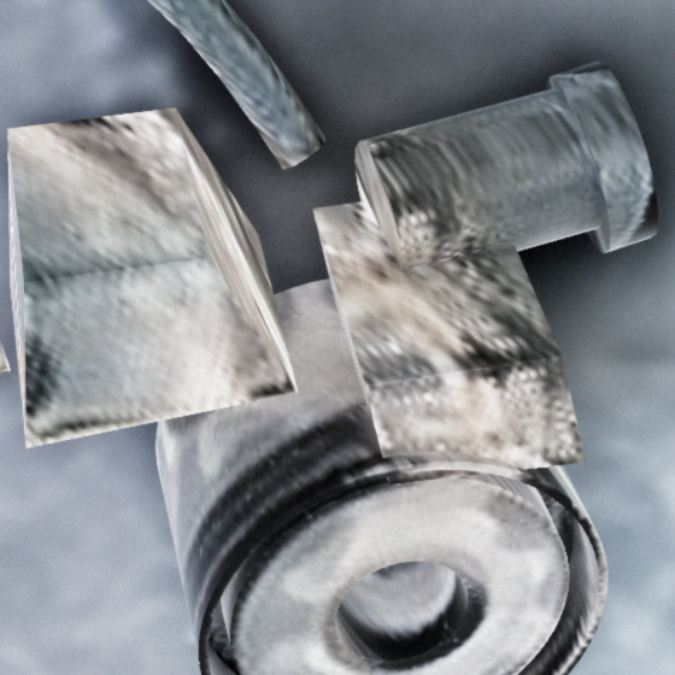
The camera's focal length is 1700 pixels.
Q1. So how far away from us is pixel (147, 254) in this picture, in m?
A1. ~0.156 m

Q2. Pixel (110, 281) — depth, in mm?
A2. ~155 mm

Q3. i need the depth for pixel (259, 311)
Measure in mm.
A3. ~162 mm

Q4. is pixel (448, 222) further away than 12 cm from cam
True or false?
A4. true

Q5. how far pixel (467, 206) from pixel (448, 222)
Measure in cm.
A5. ~0.2 cm

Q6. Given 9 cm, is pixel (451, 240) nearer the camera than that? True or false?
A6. false

